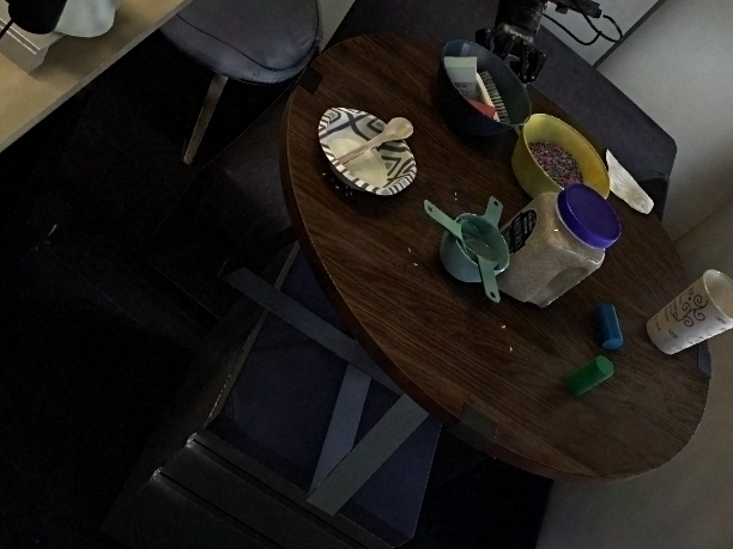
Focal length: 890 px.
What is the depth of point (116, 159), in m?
2.477
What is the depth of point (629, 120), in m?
2.451
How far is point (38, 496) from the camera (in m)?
1.841
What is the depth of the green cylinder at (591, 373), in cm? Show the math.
True size ≈ 6.6 cm
Edge pixels: (567, 389), (609, 362)
Size in pixels = √((609 - 567)² + (389 - 362)²) = 50 px
Depth = focal length · true size / size in pixels = 890 · 6.6 / 50 = 117.5 cm
